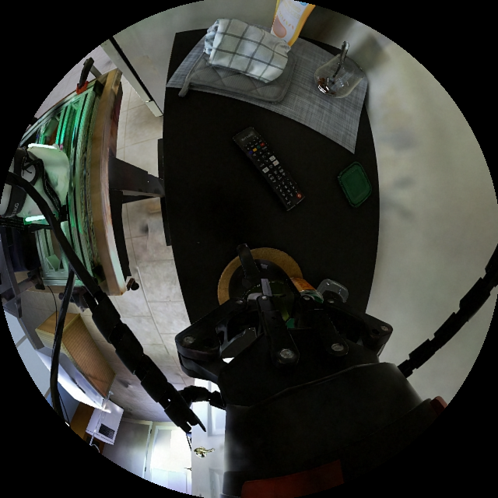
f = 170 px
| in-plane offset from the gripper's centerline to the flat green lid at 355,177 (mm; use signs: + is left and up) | (-222, 159) |
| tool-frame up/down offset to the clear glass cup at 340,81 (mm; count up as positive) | 353 |
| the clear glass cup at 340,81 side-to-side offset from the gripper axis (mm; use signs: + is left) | -158 |
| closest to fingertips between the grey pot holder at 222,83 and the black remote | black remote |
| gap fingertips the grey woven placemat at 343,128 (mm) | 395 |
